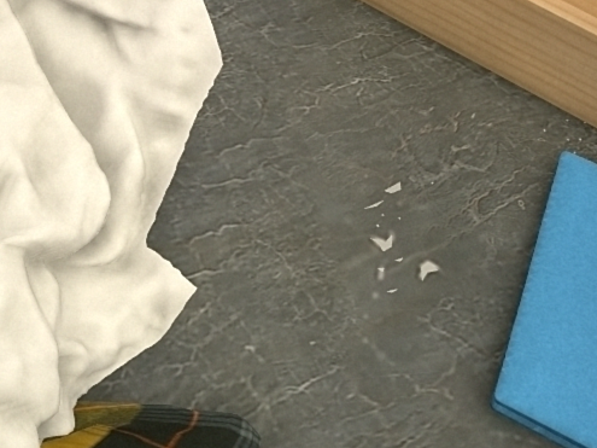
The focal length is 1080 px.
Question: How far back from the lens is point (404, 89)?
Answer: Estimated at 59.5cm.

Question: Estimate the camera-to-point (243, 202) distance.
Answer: About 53.3cm from the camera.

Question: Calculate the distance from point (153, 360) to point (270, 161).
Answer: 13.0cm

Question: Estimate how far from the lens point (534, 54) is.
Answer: Looks like 58.8cm.

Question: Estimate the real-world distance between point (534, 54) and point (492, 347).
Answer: 17.1cm

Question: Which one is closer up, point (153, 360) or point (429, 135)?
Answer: The closer one is point (153, 360).

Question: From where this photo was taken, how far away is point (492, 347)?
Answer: Looks like 50.7cm.

